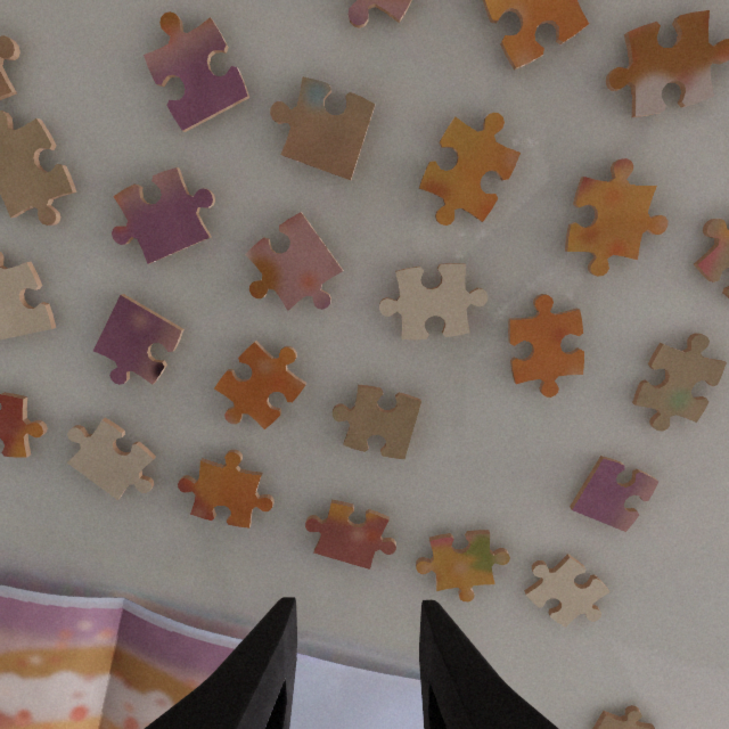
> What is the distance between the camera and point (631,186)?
Along the camera's viewing axis, point (631,186) is 12.3 cm out.
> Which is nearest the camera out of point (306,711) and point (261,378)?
Between point (306,711) and point (261,378), the one closer to the camera is point (261,378).
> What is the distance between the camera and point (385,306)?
The distance from the camera to point (385,306) is 13.2 cm.
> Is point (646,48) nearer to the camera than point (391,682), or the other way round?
Between point (646,48) and point (391,682), the nearer to the camera turns out to be point (646,48).
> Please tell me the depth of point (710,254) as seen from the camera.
The distance from the camera to point (710,254) is 12.7 cm.
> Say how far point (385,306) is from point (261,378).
Point (385,306) and point (261,378) sit about 3.8 cm from each other.
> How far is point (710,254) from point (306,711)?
Point (306,711) lies at a distance from point (710,254) of about 17.4 cm.
